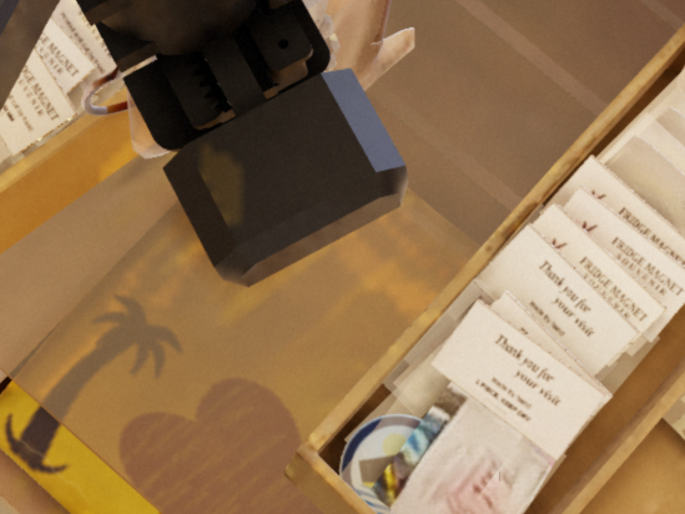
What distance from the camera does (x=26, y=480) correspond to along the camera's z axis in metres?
1.007

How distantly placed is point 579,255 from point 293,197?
249mm

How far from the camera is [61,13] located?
2.393 ft

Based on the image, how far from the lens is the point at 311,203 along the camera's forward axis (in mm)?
486

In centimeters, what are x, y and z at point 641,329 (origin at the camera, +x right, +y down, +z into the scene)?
(11.9, 2.9, 70.5)

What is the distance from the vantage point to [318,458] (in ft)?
2.207

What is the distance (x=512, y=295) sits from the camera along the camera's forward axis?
71.2cm

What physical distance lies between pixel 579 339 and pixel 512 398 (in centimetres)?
3.7

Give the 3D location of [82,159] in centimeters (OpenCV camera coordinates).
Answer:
(-10.4, -3.9, 69.3)

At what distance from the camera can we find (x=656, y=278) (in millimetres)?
713

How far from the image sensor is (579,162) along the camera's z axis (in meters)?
0.777

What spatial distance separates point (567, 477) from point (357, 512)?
0.109m

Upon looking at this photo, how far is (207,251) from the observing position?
49.4 centimetres
